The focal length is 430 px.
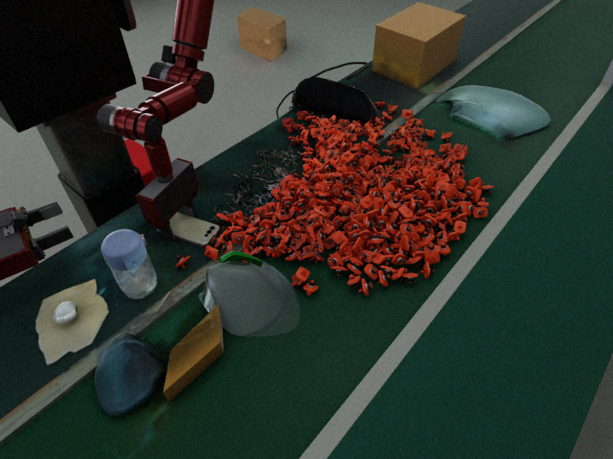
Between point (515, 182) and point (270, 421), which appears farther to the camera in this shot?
point (515, 182)

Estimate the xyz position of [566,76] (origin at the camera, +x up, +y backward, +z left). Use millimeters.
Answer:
(582, -1643, -984)

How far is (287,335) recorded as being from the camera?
0.882 meters

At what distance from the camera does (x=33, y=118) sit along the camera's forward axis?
0.906 metres

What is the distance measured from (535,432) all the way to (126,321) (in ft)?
2.604

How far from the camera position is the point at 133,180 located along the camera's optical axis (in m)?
1.177

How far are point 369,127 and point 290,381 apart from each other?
83.9cm

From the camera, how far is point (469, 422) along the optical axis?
748 millimetres

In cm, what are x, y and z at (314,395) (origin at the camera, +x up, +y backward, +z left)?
(-30.5, -79.5, -1.4)

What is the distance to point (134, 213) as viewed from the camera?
112.3 centimetres

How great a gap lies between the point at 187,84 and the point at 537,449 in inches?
39.63

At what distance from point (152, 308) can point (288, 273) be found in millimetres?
301

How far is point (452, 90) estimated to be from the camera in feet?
5.065

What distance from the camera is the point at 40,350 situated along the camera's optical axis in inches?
33.60

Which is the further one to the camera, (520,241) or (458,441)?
(520,241)

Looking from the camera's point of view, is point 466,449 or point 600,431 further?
point 600,431

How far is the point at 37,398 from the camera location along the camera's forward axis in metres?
0.785
